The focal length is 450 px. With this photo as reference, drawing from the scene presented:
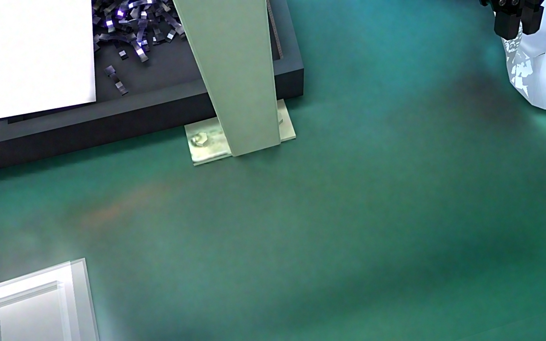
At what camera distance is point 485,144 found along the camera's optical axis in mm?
352

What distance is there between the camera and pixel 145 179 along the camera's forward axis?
1.163ft

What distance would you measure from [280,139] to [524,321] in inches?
8.31

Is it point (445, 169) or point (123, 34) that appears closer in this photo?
point (445, 169)

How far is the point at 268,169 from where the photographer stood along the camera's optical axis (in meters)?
0.35

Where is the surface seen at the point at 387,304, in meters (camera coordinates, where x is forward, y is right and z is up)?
(0.310, 0.079, -0.092)

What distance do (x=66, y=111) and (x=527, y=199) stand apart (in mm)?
347

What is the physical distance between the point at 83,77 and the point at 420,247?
0.28m

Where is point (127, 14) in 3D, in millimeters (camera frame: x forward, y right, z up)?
(392, -125, 135)

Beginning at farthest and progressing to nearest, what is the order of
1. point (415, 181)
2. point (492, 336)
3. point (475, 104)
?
point (475, 104), point (415, 181), point (492, 336)

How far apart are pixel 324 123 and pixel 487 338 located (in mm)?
191

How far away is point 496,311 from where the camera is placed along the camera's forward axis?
0.30 meters

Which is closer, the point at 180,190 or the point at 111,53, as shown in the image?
the point at 180,190

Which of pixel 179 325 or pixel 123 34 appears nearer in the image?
pixel 179 325

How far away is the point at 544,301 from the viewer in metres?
0.31

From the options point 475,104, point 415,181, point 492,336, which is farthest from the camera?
point 475,104

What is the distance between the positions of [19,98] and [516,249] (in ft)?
1.24

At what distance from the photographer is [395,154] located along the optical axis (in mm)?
352

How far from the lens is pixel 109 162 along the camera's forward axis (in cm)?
36.2

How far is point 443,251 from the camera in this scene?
1.057ft

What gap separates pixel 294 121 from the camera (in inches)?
14.48

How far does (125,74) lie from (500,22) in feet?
0.96

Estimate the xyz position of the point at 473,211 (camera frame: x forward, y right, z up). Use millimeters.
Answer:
(332, 147, -30)
